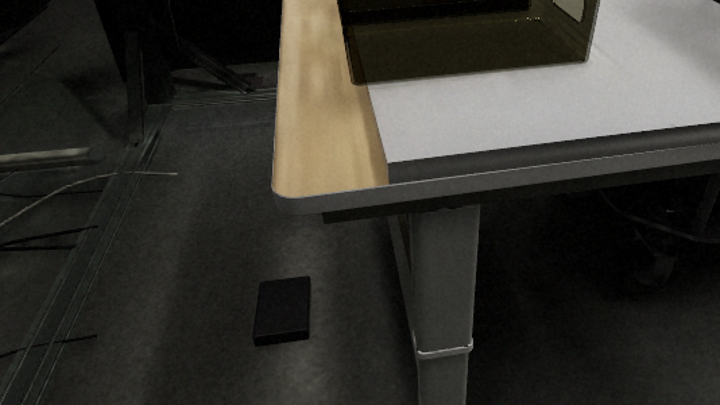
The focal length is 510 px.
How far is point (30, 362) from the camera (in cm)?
99.5
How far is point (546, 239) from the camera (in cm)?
126.5
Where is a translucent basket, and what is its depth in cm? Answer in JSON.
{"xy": [517, 26], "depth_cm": 51.2}
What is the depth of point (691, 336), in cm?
104.1
